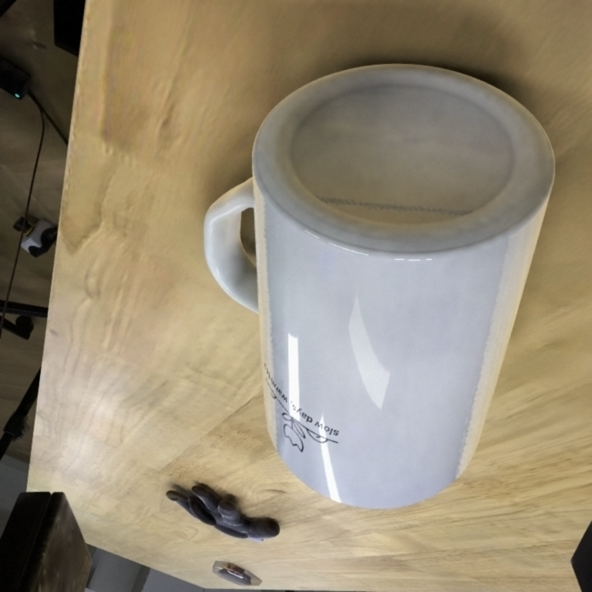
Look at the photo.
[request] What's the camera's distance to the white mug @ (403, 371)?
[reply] Approximately 14.6 cm.
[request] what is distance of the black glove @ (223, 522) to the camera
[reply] The camera is 69.1 cm from the black glove @ (223, 522).
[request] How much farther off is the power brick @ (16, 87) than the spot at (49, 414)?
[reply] Around 60.5 cm deeper.
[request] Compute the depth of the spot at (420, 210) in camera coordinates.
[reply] 12.6 cm from the camera.
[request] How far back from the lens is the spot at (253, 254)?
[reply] 25.4 cm or so.
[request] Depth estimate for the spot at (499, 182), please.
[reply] Estimated at 13.0 cm.
